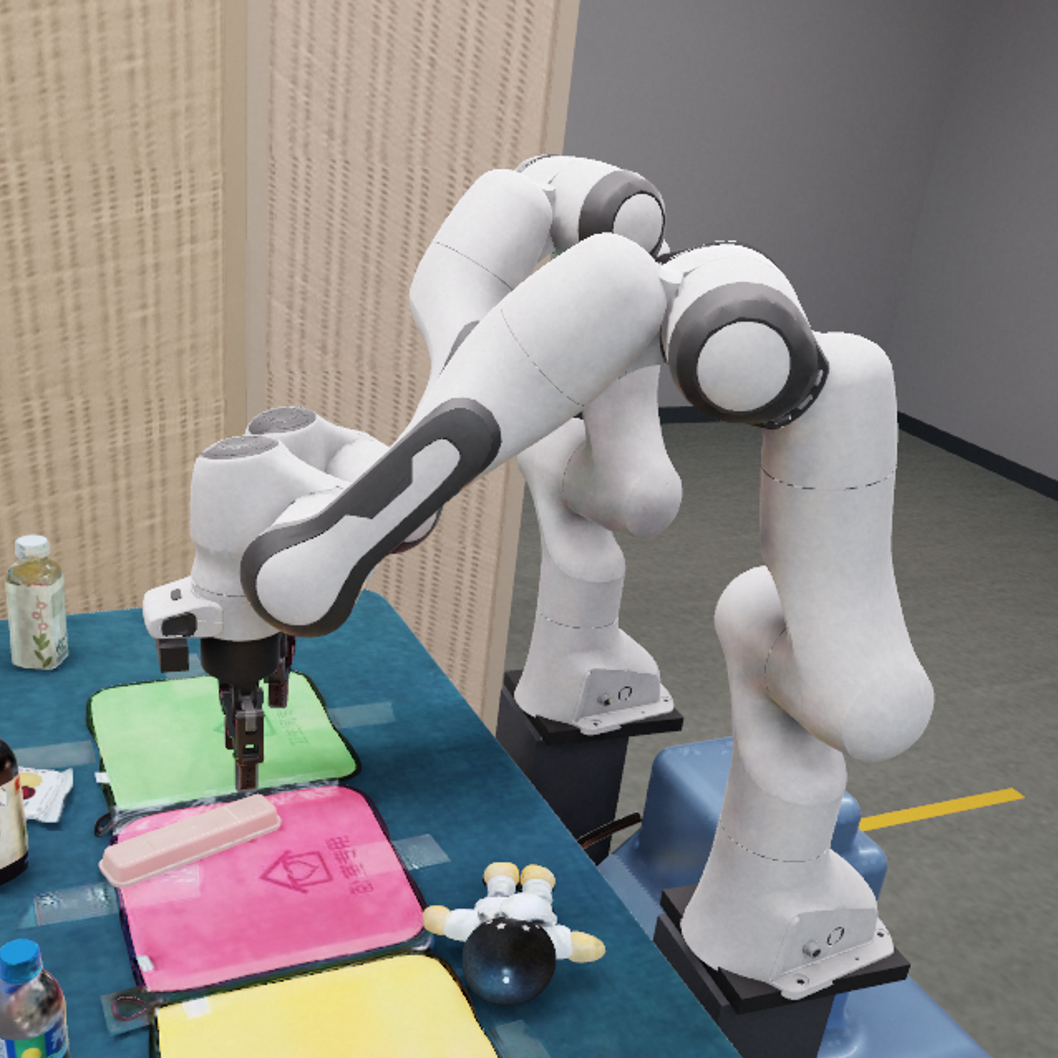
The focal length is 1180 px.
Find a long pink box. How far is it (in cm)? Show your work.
Position in the image: (213, 825)
Opposite edges: (102, 872), (275, 808)
Span in the image = sqrt((275 - 102)**2 + (872 - 808)**2) = 184 px
True span ~ 19.6 cm
Depth = focal length * true span / span in the image = 1180 * 19.6 / 184 = 125.7 cm
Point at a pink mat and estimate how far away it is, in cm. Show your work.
Position in the image: (347, 864)
Opposite edges: (119, 921), (440, 847)
Span in the image = sqrt((440 - 119)**2 + (921 - 847)**2) = 329 px
True span ~ 35.4 cm
Depth = focal length * true span / span in the image = 1180 * 35.4 / 329 = 127.0 cm
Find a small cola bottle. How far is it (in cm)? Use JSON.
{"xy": [40, 1002], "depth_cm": 92.6}
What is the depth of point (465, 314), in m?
1.227
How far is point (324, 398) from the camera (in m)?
2.094
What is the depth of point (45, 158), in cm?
178.8
